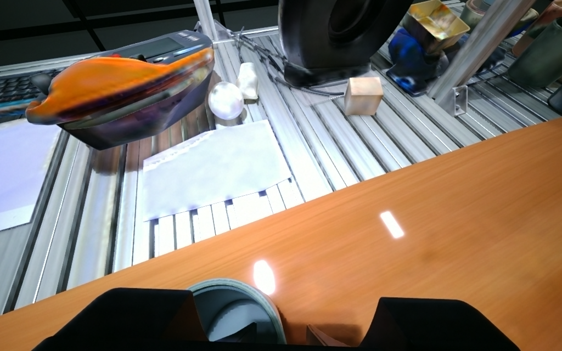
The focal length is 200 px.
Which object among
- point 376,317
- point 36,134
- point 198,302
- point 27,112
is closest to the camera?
point 376,317

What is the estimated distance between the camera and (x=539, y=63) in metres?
0.356

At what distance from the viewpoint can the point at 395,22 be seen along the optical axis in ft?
1.112

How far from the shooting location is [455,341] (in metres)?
0.034

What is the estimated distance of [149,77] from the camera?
22.2cm

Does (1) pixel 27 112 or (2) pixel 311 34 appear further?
(2) pixel 311 34

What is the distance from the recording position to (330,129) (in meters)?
0.323

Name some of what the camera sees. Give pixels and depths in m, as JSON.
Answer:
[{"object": "wooden cube", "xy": [366, 93], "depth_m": 0.307}]

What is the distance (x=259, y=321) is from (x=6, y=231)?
316 millimetres

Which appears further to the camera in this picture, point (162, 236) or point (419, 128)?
point (419, 128)

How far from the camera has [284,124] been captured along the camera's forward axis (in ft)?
1.078

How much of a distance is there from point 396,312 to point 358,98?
1.072 ft

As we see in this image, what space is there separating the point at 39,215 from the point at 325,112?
0.424 metres

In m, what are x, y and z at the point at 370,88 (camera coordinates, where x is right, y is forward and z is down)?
(0.143, 0.314, -0.140)

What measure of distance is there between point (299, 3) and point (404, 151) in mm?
281

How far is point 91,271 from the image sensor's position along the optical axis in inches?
8.25

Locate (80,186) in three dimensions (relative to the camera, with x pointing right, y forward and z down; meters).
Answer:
(-0.270, 0.265, 0.015)

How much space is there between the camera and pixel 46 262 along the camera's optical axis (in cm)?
21.5
